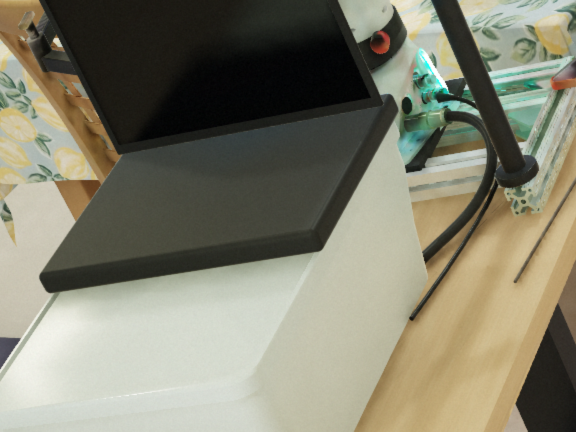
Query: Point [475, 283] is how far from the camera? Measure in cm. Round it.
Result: 289 centimetres
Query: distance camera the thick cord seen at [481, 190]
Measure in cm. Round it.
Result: 301 centimetres
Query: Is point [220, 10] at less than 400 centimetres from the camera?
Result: Yes
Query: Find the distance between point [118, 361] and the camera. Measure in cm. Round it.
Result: 267 centimetres
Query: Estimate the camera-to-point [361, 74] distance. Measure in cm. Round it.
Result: 283 centimetres
